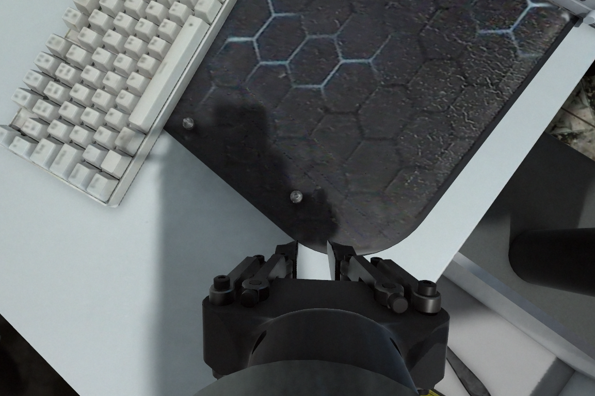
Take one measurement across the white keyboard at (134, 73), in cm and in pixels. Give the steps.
Physical size ≈ 13.1 cm
Endpoints: (65, 33), (179, 99)
Size in the image = sqrt((179 - 65)^2 + (99 - 33)^2) = 132 px
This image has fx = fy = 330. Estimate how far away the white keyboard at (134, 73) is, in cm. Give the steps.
Distance from the camera = focal length * physical size / size in the image = 330 * 13.1 / 132 = 32.8 cm
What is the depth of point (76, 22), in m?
0.297
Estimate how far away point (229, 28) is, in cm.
32.6
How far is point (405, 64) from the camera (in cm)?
30.1
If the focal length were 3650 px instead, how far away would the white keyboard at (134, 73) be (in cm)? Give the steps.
Distance from the camera = focal length * physical size / size in the image = 3650 * 13.1 / 132 = 362.2 cm
